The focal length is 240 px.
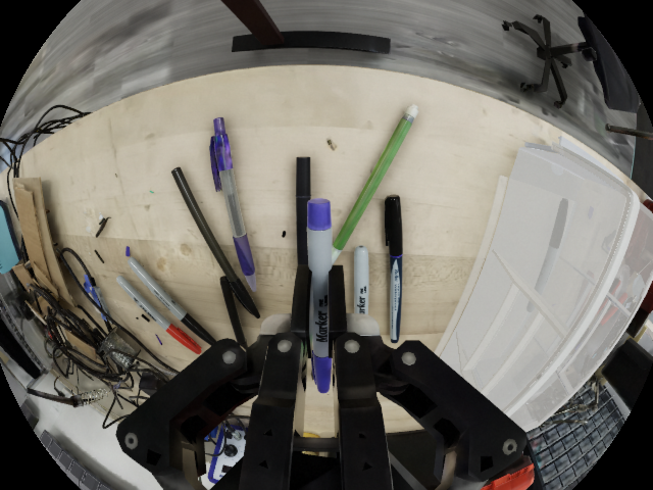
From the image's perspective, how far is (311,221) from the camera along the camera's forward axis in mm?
95

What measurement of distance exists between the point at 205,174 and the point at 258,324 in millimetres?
149

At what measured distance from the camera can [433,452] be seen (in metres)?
0.299

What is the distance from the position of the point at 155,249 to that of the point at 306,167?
0.549 feet

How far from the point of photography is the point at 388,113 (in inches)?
5.53

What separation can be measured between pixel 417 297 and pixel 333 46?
100.3 cm

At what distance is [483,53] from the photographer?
736 mm

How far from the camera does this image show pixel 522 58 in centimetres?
69.7

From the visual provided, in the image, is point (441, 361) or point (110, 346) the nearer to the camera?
point (441, 361)

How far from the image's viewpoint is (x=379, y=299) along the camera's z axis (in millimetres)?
206

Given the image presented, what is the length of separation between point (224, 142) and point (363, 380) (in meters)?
0.158

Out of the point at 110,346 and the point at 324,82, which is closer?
the point at 324,82

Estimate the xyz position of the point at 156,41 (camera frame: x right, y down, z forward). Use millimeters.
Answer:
(-921, -1103, 717)

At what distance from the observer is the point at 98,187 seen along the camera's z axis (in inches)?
6.39

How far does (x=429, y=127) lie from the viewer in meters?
0.142

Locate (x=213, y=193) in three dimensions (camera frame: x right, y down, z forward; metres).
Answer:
(-0.087, -0.040, 0.167)

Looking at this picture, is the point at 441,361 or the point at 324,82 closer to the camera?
the point at 441,361
